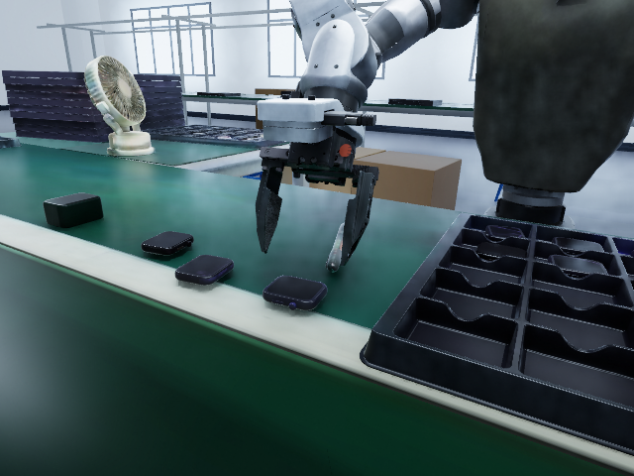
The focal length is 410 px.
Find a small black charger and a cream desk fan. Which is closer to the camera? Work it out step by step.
Small black charger: pixel (85, 205), depth ~ 50.0 cm
Cream desk fan: pixel (107, 77), depth ~ 91.3 cm
Depths: 50.0 < 91.3
Closer: small black charger
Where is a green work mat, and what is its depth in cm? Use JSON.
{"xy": [164, 152], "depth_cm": 100.9}
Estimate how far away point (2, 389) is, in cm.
24.0
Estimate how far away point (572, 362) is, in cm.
26.6
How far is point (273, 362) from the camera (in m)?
0.27
